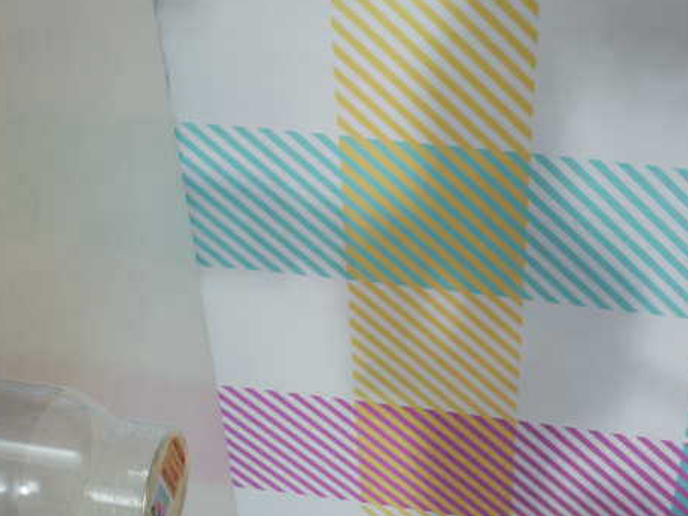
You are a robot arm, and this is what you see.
Q: Depth of the point at (624,346) from the viewer? Roughly is fine. Reply in plain English.
A: 67 centimeters.
Q: I'd like to know the distance between the point at (224,402) and the point at (419,465). Roughly is fine. Reply in plain English.
A: 11 centimeters
Q: Kindly provide the distance between the point at (274,301) and the point at (149,50). Roughly is fine. Reply in plain English.
A: That's roughly 16 centimeters.
Q: The point at (419,465) — depth? Roughly is fine. Reply in plain English.
A: 76 centimeters.
Q: Give the 3D distance separating the point at (277,327) and the point at (406,280). Roughly is fine. Reply in plain English.
A: I'd say 8 centimeters.
